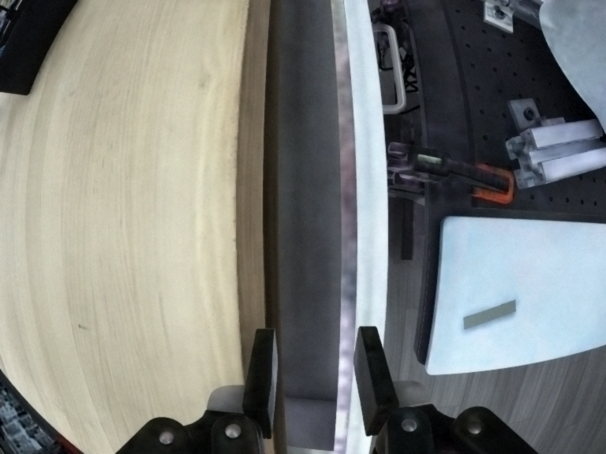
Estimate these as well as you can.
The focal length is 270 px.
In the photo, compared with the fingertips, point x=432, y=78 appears higher.
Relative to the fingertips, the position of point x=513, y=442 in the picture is lower.
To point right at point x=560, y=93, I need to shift 27 centimeters to the right and 15 centimeters up.
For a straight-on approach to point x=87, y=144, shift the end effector 15 centimeters to the left and 8 centimeters up.
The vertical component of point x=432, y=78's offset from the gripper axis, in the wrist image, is 13 centimeters up.
